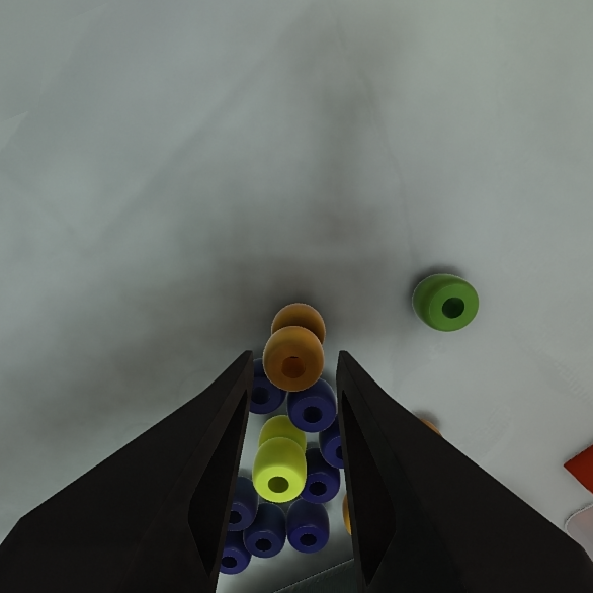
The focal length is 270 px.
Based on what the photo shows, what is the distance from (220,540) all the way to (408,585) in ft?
0.18

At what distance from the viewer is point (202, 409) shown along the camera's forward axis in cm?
6.7

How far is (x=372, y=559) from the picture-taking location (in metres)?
0.07

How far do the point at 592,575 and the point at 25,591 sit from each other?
0.222ft

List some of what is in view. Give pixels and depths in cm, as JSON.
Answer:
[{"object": "dark blue bead", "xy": [271, 521], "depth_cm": 17.5}, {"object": "yellow bead", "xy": [279, 474], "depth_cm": 13.6}, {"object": "green bead", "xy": [443, 307], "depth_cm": 14.7}]

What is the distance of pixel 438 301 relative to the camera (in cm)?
13.1

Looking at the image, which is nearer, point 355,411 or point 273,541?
point 355,411

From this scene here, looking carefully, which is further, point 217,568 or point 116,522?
point 217,568

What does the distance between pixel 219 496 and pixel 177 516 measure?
4.0 cm

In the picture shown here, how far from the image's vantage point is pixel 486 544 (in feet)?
0.12

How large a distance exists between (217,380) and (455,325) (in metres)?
0.12

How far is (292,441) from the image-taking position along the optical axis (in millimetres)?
149

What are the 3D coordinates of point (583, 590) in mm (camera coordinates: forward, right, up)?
(32, 33, -34)

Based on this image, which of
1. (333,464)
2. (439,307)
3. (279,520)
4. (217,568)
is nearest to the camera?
(217,568)

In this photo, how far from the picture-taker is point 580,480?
0.17 metres

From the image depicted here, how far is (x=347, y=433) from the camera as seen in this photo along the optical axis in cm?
9.1

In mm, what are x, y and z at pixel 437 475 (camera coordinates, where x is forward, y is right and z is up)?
(47, 24, -31)

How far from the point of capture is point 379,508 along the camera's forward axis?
0.08 m
